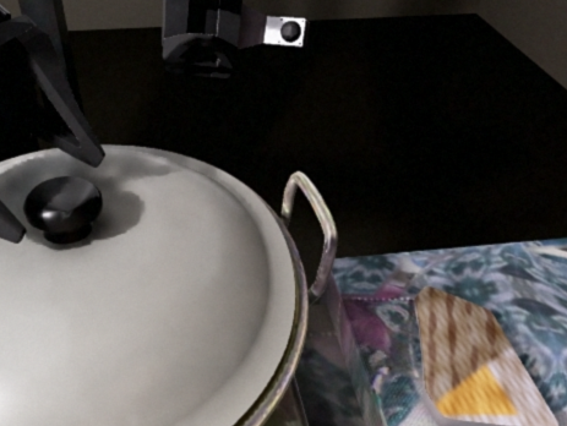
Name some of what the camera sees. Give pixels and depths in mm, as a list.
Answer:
- small flat block (467, 358): 431 mm
- metal pot lid (186, 311): 275 mm

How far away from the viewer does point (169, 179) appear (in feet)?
1.130

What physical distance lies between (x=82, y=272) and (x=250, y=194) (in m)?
0.143

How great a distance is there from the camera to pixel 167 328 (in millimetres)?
266

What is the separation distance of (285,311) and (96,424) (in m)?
0.121

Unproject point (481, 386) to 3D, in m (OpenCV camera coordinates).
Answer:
(0.143, 0.126, 0.412)

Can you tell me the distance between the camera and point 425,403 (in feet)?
1.358

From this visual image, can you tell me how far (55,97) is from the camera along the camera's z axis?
0.284 metres

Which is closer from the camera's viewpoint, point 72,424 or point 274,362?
point 72,424

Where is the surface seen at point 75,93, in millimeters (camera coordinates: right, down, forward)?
(-339, -193, 827)

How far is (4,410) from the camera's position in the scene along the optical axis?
9.12 inches

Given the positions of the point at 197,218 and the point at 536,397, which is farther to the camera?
the point at 536,397

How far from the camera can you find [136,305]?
0.269 meters

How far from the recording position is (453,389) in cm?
40.7

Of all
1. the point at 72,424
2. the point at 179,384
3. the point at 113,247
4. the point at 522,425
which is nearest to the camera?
the point at 72,424

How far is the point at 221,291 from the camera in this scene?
0.957ft

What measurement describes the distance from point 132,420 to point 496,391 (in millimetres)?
279
